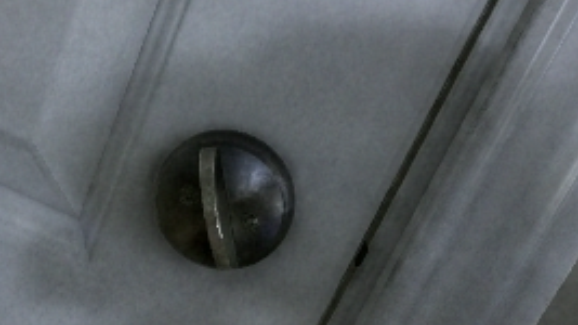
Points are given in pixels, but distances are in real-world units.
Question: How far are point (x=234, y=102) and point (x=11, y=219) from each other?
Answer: 0.120 metres

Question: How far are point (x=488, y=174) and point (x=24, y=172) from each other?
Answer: 0.202 metres

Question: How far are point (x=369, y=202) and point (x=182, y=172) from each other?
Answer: 0.081 metres

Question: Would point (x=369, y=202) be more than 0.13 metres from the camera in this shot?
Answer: yes

